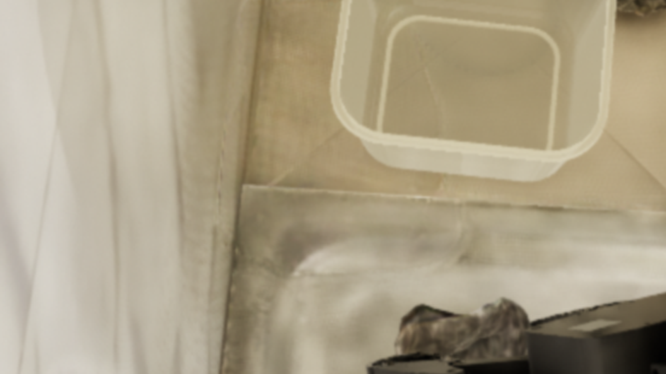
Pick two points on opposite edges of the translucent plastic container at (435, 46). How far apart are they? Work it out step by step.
Physical size ≈ 14.7 cm
Edge pixels: (336, 39), (611, 60)
Size in pixels = √((611 - 336)² + (60 - 39)²) = 276 px
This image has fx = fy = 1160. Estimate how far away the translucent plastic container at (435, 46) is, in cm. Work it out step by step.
Depth = focal length · physical size / size in pixels = 1160 · 14.7 / 276 = 61.8 cm
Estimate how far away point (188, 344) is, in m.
0.528
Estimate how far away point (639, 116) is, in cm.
68.3
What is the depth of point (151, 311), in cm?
45.2
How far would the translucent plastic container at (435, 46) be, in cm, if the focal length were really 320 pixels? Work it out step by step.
Depth = focal length · physical size / size in pixels = 320 · 14.7 / 276 = 17.0 cm
